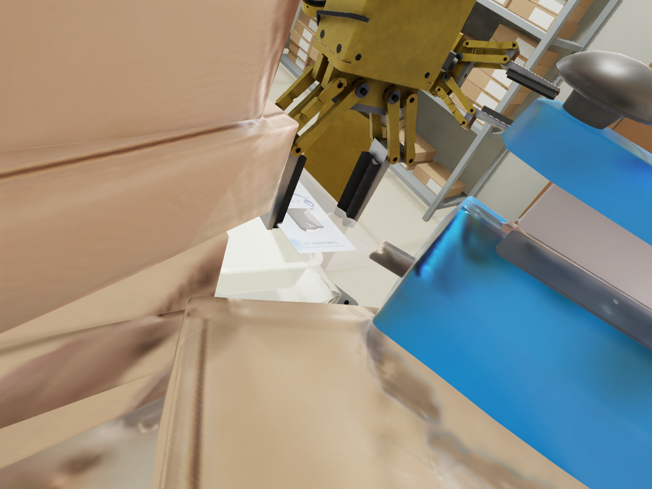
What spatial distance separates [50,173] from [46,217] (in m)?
0.014

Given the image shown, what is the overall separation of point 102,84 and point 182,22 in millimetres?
31

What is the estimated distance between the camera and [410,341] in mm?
243

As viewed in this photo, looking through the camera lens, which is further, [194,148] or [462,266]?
[462,266]

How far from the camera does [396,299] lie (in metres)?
0.236

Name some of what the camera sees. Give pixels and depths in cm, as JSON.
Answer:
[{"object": "cardboard box", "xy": [54, 252], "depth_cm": 14.0}]

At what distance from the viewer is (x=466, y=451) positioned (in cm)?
22.1

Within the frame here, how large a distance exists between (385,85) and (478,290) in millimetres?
163

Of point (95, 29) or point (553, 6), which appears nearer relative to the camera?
point (95, 29)

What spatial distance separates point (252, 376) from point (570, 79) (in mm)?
188

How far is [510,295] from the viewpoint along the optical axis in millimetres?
213

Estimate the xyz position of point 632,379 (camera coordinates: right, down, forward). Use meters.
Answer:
(0.143, 0.063, 0.201)

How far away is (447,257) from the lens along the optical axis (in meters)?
0.220

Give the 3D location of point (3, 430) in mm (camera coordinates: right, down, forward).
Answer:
(-182, 105, 243)

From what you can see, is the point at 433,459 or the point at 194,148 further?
the point at 433,459

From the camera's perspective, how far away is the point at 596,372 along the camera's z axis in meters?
0.204

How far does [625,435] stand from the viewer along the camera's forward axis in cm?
20.3

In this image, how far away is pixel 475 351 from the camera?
0.736 feet
